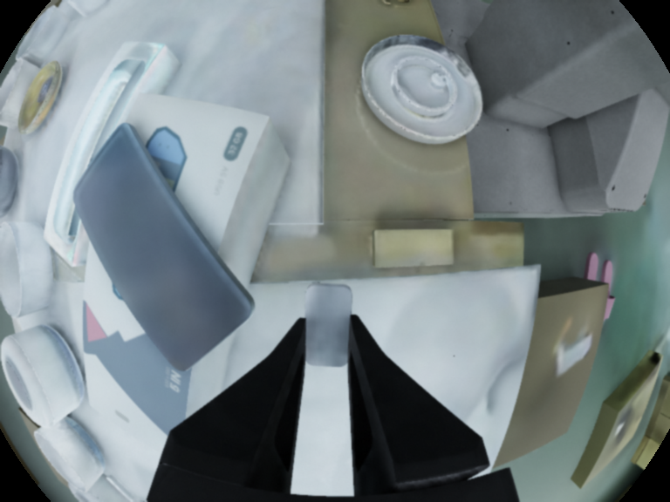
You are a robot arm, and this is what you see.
| the small grey rectangular block at (335, 306) ↔ the white round lid at (404, 86) distance | 24cm |
| camera depth of the white printed carton at (235, 175) | 13cm |
| the short white cylinder at (61, 359) camera depth | 19cm |
| the spot at pixel (155, 253) to the yellow-tan rectangular block at (388, 242) straight line | 18cm |
